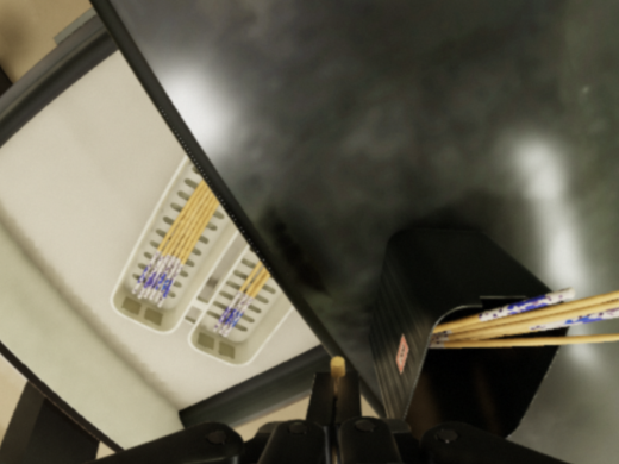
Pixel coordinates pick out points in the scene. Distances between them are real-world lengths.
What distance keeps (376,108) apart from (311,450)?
278mm

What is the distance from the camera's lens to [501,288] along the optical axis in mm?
278

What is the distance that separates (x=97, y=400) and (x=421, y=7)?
0.583m

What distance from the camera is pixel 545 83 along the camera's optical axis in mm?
324

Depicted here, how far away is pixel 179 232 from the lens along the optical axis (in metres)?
0.548

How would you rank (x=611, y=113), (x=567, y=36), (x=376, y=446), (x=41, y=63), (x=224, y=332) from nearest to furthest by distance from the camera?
(x=376, y=446) → (x=567, y=36) → (x=611, y=113) → (x=41, y=63) → (x=224, y=332)

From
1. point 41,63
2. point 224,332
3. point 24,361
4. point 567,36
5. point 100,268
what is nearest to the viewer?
point 567,36

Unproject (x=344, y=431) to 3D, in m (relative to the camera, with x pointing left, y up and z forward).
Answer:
(-0.007, -0.044, 0.094)

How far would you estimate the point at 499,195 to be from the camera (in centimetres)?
36.8

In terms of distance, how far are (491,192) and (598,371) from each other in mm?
349

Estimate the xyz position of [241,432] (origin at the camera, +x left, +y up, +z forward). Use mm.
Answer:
(281, -781, 1664)

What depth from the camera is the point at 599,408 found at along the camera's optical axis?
0.550 meters

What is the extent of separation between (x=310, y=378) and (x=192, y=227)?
0.282m

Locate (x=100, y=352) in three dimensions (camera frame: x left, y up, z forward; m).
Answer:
(0.306, -0.170, 0.602)

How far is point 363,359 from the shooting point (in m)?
0.435

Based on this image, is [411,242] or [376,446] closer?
[376,446]

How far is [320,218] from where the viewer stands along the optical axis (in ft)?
1.182

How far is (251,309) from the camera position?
619mm

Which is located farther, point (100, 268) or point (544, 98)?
point (100, 268)

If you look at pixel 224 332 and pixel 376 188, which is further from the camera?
pixel 224 332

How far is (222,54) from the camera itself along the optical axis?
11.63 inches

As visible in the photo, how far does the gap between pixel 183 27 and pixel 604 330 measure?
1.792 feet

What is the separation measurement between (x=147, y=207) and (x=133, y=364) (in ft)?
0.868
